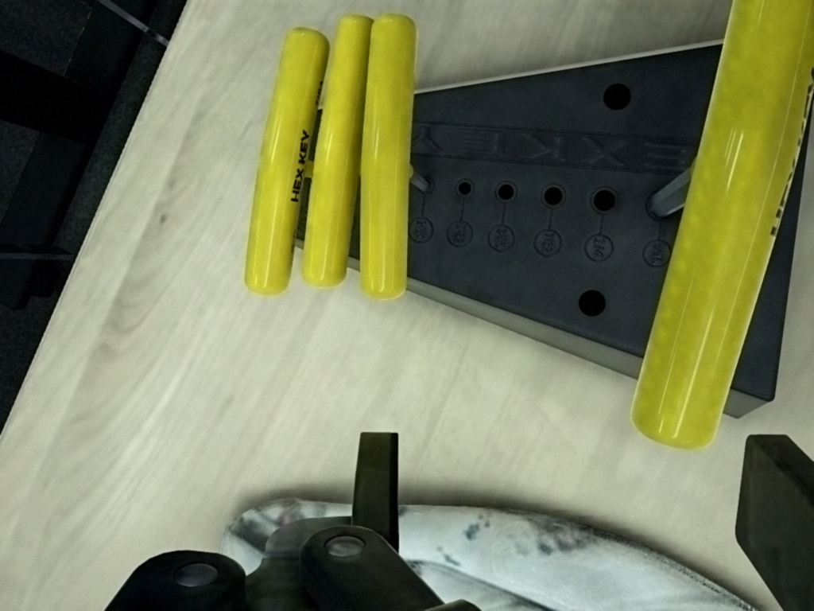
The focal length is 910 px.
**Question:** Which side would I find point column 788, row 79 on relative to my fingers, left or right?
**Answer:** Hmm, right.

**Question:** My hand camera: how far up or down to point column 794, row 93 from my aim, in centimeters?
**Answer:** About 6.7 centimetres up.

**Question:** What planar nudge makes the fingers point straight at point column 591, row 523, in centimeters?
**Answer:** Needs 4.9 centimetres right and 11.2 centimetres down to point at point column 591, row 523.

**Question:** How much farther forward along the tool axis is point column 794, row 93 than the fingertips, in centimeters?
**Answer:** 2.8 centimetres forward.

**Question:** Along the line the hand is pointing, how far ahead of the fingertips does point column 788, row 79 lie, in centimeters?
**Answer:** 2.8 centimetres.

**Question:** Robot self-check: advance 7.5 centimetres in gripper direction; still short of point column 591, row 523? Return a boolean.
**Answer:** true

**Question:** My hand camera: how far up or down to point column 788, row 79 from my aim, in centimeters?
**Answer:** Approximately 7.0 centimetres up.

